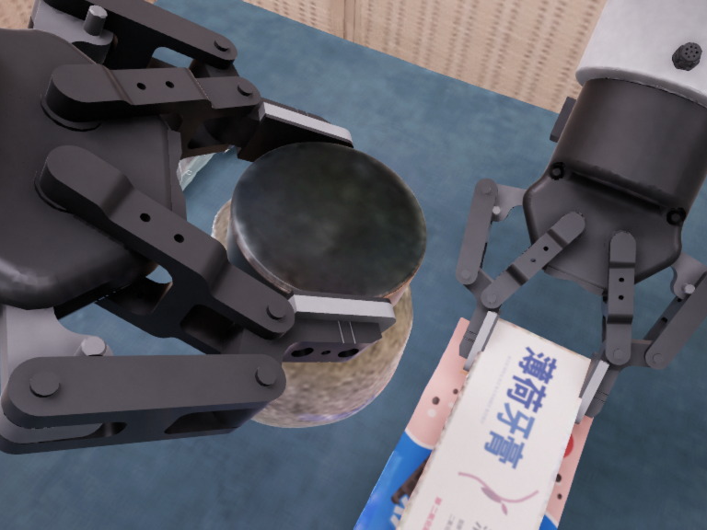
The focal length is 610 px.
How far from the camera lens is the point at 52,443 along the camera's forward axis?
13.0cm

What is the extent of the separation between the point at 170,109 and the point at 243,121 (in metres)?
0.033

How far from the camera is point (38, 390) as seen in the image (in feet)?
0.378

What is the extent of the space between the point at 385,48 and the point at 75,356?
3.885 ft

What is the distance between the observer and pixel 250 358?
0.147 meters

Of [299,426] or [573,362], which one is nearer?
[299,426]

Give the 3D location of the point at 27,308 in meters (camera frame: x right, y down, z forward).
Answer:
(-0.069, 0.009, 0.130)

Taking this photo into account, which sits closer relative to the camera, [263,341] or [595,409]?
[263,341]

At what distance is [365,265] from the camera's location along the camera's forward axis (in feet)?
0.624

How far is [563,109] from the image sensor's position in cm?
37.5

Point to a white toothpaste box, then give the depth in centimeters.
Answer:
(492, 436), 30.8 centimeters

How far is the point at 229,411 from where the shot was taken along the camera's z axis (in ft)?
0.493

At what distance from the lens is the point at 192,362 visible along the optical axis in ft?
0.451

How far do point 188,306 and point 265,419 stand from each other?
0.084 metres

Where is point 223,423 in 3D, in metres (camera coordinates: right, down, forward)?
(-0.033, 0.040, 0.155)

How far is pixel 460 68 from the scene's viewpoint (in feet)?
3.705

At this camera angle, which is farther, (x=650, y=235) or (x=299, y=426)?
(x=650, y=235)

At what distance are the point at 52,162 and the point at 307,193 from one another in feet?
0.271
